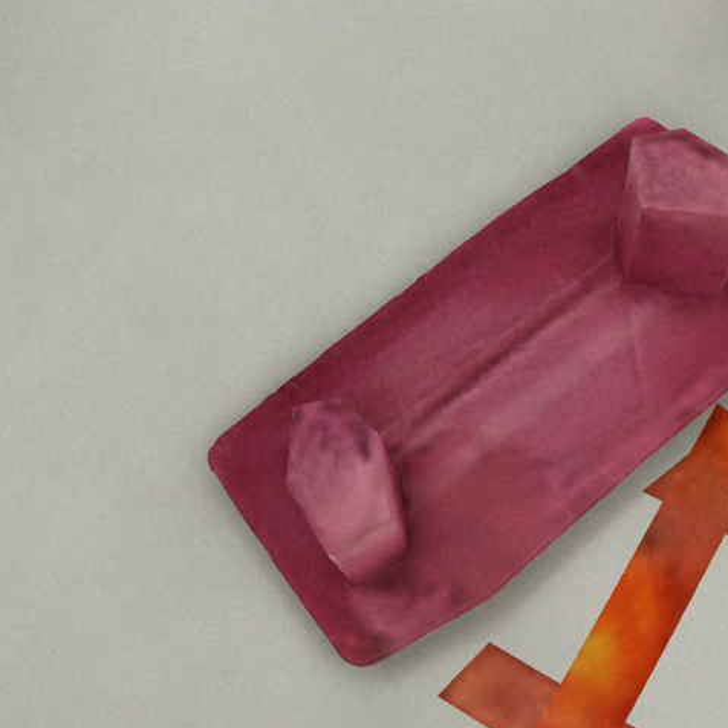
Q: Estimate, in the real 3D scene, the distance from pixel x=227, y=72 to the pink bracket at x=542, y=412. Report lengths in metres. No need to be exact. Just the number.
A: 0.14
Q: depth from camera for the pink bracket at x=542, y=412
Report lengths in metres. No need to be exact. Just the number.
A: 0.26
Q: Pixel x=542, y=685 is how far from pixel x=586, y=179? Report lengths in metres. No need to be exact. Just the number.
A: 0.13
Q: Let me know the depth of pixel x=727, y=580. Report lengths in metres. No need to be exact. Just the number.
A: 0.25
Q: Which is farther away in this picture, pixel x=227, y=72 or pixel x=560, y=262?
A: pixel x=227, y=72
